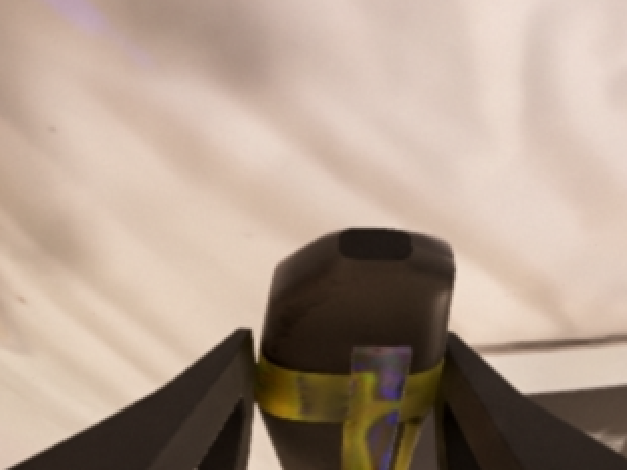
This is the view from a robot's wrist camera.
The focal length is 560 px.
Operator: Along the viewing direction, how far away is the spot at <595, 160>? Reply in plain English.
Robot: From where the picture was taken, the spot at <595, 160> is about 16.3 centimetres away.
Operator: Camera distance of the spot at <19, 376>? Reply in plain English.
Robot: The depth of the spot at <19, 376> is 26.6 centimetres.
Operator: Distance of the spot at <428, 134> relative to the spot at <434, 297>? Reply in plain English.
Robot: The actual distance between the spot at <434, 297> and the spot at <428, 134> is close to 8.6 centimetres.
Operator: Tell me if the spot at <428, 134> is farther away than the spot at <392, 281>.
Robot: yes
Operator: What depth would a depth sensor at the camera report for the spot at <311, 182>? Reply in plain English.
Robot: In this image, the depth of the spot at <311, 182> is roughly 17.5 centimetres.
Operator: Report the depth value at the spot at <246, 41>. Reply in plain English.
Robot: The z-distance from the camera to the spot at <246, 41> is 14.5 centimetres.
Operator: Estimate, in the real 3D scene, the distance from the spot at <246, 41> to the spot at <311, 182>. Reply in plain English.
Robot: The spot at <311, 182> lies at a distance from the spot at <246, 41> of about 5.0 centimetres.
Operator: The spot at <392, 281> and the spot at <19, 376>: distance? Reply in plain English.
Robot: Going straight from the spot at <392, 281> to the spot at <19, 376> covers 25.8 centimetres.
